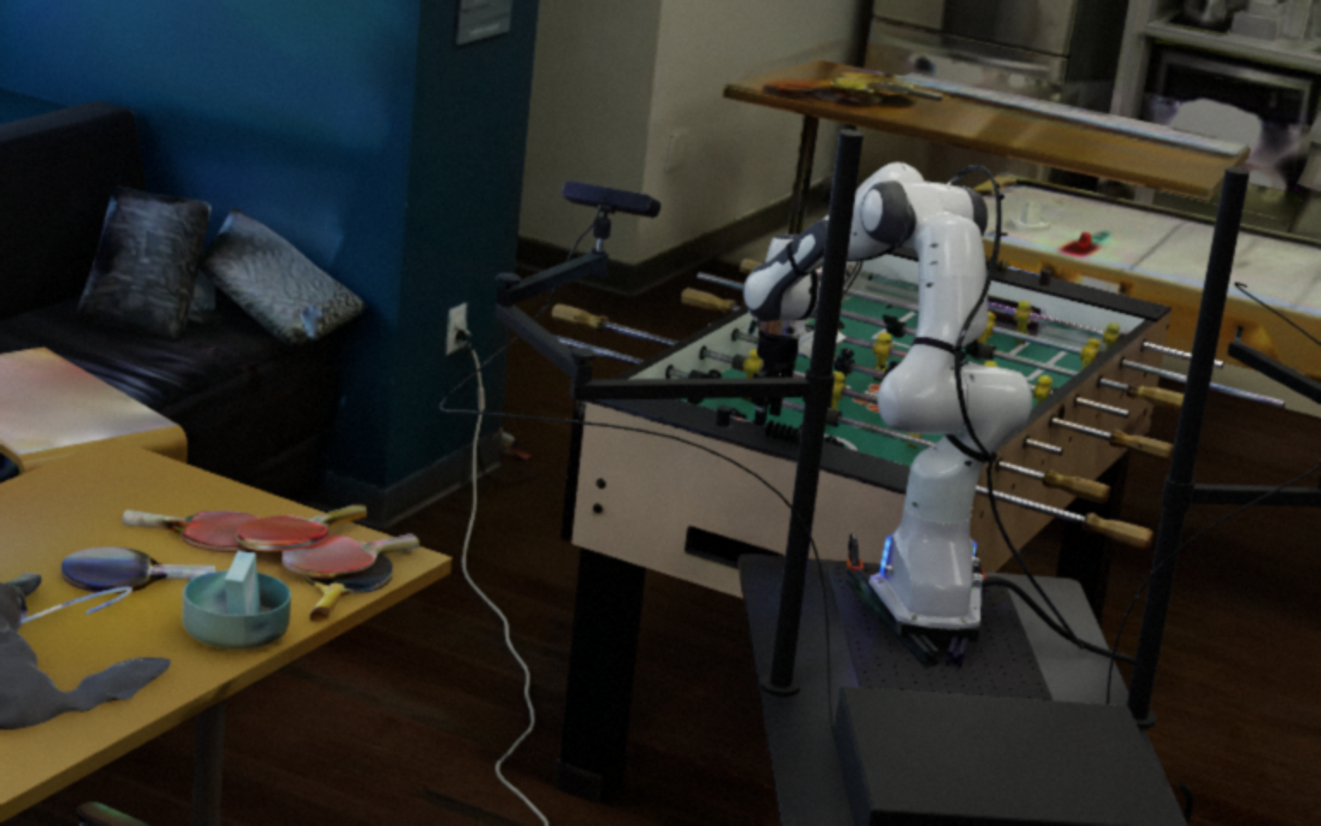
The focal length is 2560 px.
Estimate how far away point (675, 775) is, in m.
5.292
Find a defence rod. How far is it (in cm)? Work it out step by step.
Pixel: (1051, 480)
Endpoints: (999, 464), (1109, 495)
Size in the image = √((1109 − 999)² + (495 − 464)²) = 114 px
Actual size ≈ 21.9 cm
Distance = focal length × actual size ÷ size in the image = 2560 × 21.9 ÷ 114 = 491.8 cm
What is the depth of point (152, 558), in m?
4.191
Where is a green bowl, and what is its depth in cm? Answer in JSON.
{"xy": [198, 610], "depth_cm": 391.6}
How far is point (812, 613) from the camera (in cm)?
424.0
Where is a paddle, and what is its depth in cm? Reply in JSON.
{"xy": [190, 529], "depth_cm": 430.4}
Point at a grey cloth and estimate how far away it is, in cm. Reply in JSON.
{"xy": [18, 675], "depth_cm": 367.7}
